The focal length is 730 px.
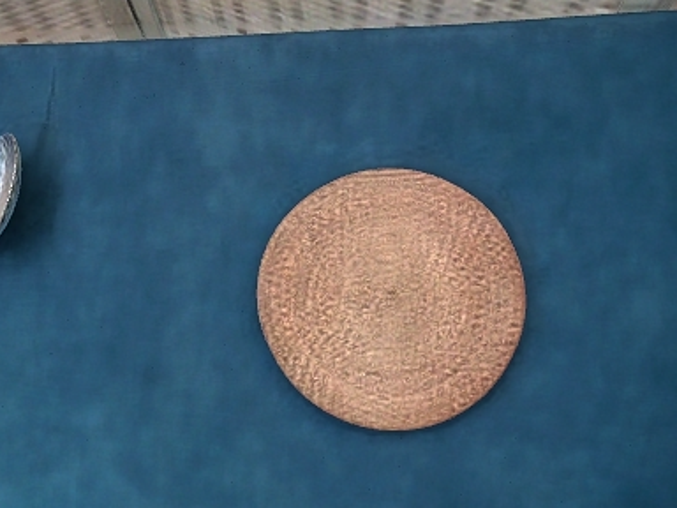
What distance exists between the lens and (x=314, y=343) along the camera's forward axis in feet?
1.355

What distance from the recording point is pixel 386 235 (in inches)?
17.03

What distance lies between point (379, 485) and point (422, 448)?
31 millimetres

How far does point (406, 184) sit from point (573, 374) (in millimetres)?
147

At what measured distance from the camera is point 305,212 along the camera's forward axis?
438 mm

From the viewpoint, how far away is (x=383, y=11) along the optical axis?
65.2cm

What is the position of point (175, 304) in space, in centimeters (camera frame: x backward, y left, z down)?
(-42.8, 9.7, 3.0)

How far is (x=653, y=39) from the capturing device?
48.0 cm

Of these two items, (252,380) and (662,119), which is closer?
(252,380)

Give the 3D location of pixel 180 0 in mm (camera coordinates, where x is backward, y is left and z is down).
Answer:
(-761, 166, -267)

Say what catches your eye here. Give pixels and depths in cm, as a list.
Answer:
- round woven coaster [429,300]: 42.0 cm

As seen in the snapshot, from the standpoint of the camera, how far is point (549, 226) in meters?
0.440

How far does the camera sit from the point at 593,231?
1.439 ft

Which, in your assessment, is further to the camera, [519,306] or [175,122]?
[175,122]

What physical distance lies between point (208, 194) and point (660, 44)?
30.9 centimetres

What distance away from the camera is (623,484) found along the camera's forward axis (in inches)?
15.49

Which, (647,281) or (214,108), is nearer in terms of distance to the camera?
(647,281)

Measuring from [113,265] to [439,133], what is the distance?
0.716ft
